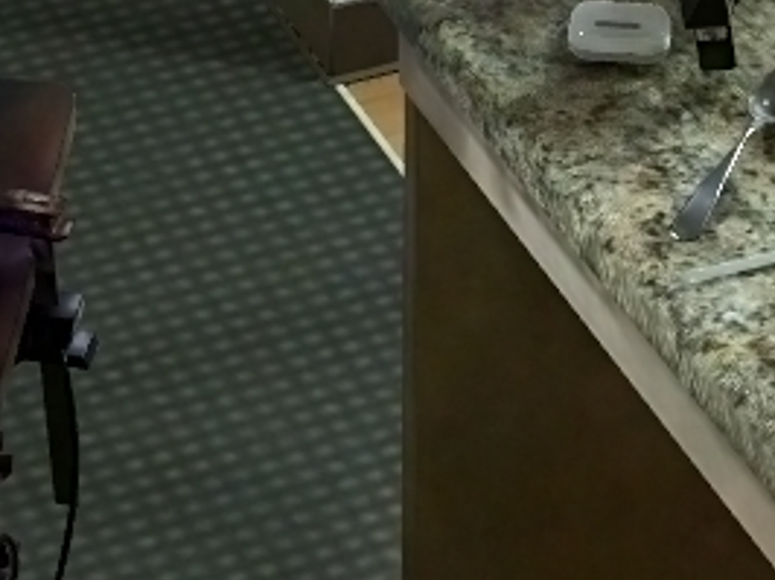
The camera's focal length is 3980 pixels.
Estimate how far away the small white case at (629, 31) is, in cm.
236.4
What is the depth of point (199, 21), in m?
4.078
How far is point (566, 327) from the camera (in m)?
2.630
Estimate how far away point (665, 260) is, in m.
2.192
